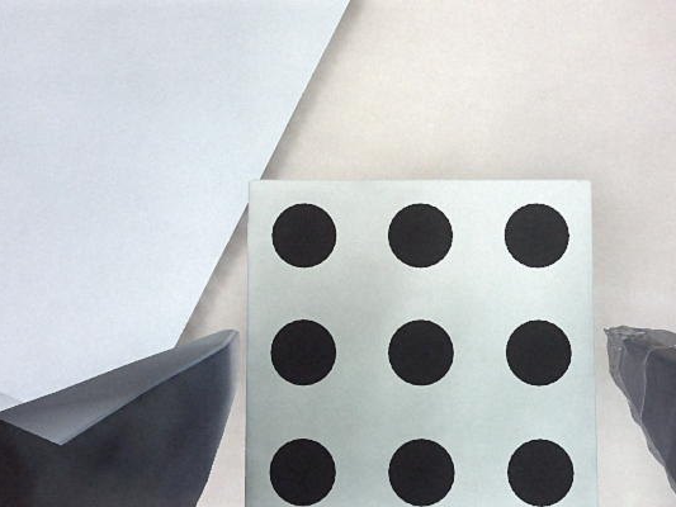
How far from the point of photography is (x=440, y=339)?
8.6 centimetres

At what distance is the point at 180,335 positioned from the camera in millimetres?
141

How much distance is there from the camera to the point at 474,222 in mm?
87

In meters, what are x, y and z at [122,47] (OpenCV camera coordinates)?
(-0.057, -0.055, 0.146)

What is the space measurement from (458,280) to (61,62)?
0.123 m

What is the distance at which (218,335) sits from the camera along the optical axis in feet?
0.336

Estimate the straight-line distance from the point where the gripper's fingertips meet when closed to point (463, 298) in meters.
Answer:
0.028

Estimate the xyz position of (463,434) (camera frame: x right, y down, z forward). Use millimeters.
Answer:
(20, 29, 85)

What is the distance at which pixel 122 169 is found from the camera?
144 millimetres

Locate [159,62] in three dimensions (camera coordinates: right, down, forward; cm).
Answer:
(-4.7, -5.0, 14.5)

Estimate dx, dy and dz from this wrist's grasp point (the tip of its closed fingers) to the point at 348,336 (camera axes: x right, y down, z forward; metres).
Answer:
(-0.017, -0.007, -0.023)

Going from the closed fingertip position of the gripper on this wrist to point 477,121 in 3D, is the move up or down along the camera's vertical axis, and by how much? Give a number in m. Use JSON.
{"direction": "up", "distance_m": 0.057}

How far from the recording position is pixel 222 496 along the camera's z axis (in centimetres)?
14.3

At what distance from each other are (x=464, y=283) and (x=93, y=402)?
2.19 inches

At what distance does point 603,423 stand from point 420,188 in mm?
94

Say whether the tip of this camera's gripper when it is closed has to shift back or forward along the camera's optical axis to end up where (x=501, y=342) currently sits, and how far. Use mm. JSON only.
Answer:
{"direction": "back", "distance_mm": 25}

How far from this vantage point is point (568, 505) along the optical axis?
0.275ft

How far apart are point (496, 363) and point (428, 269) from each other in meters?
0.019

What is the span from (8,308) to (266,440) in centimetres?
9.3

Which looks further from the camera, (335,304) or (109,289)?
(109,289)

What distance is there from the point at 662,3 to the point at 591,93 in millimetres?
32

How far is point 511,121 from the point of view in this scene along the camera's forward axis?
0.474 feet

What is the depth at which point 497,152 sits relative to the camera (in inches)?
5.68

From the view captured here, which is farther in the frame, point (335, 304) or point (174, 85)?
point (174, 85)

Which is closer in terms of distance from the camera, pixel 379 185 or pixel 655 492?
pixel 379 185
